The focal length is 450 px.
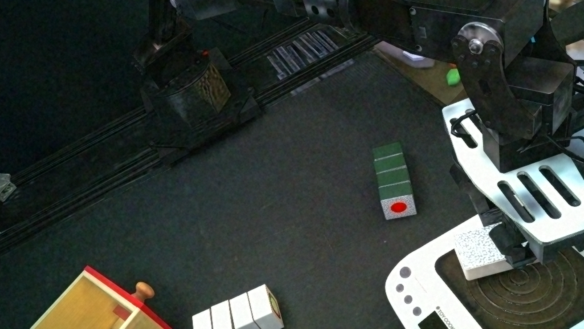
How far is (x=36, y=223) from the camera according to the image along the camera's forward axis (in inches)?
30.30

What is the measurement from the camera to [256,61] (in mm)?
926

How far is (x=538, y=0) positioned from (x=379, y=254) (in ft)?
1.09

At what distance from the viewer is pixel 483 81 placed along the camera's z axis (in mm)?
280

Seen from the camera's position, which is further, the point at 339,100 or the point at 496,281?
the point at 339,100

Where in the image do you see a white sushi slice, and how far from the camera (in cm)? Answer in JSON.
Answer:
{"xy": [239, 301], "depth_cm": 49.3}

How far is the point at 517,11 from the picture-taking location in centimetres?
23.8

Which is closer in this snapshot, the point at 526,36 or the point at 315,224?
the point at 526,36

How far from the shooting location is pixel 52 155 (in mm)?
903

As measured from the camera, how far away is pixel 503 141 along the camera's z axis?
11.88 inches

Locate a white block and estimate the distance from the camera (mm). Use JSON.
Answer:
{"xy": [257, 296], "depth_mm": 490}

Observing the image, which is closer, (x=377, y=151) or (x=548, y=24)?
(x=548, y=24)

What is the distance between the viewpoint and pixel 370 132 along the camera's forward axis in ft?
2.18

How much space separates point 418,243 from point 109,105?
0.71 m

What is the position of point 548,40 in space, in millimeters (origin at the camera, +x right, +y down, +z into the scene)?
(155, -75, 275)

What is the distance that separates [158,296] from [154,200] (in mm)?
184

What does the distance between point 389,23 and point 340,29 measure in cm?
61.5

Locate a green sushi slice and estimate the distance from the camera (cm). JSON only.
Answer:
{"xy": [398, 164], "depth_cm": 55.1}

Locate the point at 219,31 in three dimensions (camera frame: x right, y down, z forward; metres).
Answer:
(-0.152, -0.281, 0.958)

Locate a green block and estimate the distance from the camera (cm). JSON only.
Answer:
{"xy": [397, 197], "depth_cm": 51.8}

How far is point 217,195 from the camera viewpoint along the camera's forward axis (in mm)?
683
